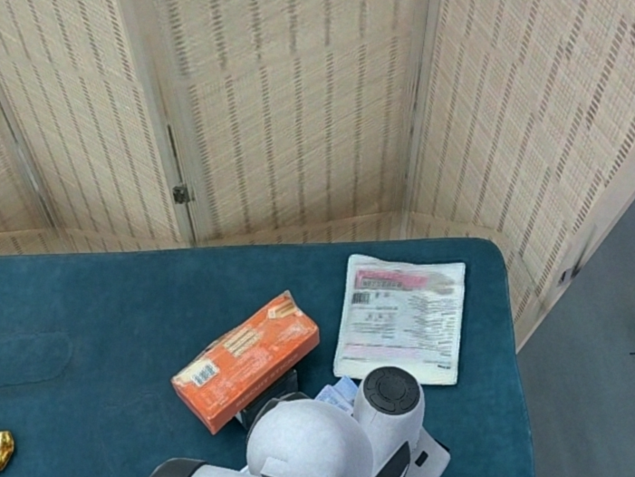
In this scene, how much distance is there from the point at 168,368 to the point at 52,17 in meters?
0.584

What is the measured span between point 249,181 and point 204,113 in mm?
251

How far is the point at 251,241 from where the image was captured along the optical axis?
1.890 metres

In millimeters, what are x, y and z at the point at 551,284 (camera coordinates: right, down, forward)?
(403, 79, 1669)

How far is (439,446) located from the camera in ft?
4.140

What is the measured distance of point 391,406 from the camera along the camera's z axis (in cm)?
112.9

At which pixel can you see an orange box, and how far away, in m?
[209,380], 1.415 m

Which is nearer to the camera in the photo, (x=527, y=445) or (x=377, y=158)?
(x=527, y=445)

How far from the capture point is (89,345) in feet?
5.221

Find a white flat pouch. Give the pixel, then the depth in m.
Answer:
[421, 337], 1.569 m

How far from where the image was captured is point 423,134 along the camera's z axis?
6.353 feet

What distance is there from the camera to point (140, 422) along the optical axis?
152.1 centimetres

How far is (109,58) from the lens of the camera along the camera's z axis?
1.394 meters

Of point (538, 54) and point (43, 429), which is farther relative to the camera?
point (43, 429)

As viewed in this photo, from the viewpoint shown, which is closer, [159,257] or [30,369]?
[30,369]

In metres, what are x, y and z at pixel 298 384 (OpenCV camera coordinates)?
(-0.031, 0.237, 1.554)

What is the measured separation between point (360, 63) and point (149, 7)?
1.671 ft

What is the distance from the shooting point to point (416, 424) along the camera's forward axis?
3.821 ft

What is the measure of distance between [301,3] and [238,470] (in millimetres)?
723
